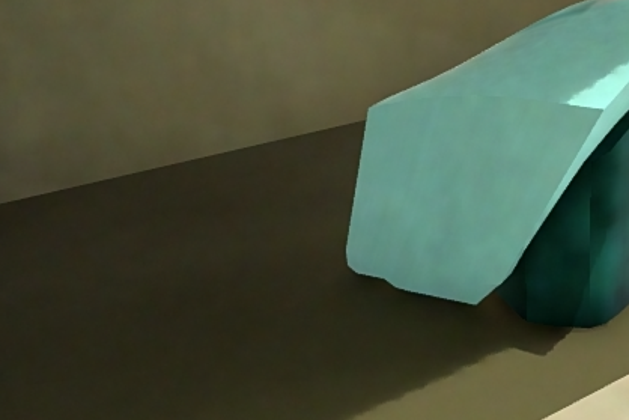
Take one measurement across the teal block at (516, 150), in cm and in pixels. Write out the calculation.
Physical span ≈ 13.6 cm
Opposite edges: (478, 300), (552, 13)
Apparent span = √((552 − 478)² + (300 − 13)²) = 296 px
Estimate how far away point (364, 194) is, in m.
0.265
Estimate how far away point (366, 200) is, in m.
0.267
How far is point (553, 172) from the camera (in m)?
0.195
